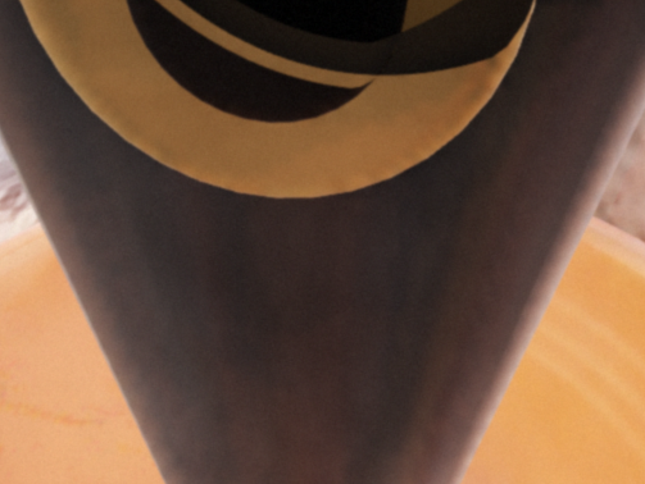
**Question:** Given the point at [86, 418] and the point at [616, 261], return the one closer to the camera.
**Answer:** the point at [616, 261]

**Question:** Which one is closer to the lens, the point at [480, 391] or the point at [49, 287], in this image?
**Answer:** the point at [480, 391]

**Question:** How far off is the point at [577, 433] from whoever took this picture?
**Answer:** 8.1 inches

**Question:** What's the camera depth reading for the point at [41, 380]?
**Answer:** 7.5 inches

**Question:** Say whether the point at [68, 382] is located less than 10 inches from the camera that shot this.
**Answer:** yes

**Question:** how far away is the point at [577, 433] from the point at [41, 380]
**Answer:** 7.2 inches

